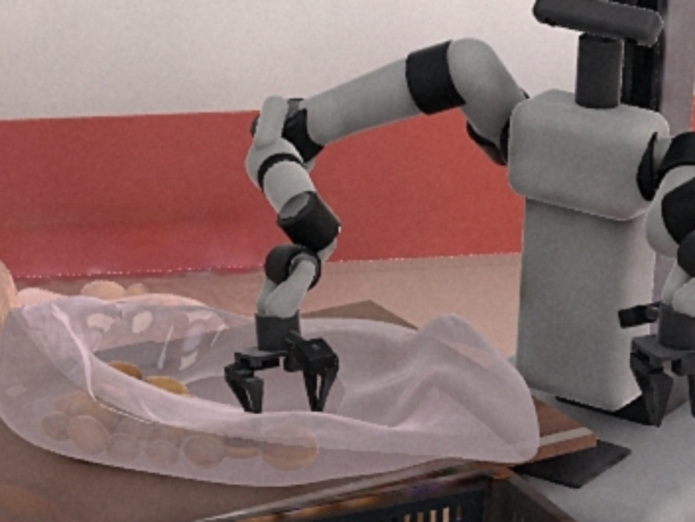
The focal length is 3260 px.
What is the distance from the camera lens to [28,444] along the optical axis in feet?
13.764

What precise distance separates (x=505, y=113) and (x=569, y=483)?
497 millimetres

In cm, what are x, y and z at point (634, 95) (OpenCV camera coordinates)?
(38.4, -22.1, 435.6)

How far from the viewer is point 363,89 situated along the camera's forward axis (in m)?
4.316

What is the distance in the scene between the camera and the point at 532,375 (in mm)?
4416

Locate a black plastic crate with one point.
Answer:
(479, 493)

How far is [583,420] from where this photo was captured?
14.724ft

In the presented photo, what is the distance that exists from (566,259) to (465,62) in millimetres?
301

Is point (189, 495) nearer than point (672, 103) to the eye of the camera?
Yes

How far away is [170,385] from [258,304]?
23.5cm

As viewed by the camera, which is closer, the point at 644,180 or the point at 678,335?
the point at 678,335

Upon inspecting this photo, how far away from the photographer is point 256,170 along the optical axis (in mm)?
4265

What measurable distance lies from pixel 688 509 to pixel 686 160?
46.3cm

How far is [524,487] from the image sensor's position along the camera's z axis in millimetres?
4074

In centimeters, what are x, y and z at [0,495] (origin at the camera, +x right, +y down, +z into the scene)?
(-42.9, 29.0, 404.8)

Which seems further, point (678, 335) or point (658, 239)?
point (658, 239)

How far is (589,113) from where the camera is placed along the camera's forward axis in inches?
167.23

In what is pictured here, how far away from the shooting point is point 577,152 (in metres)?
4.240
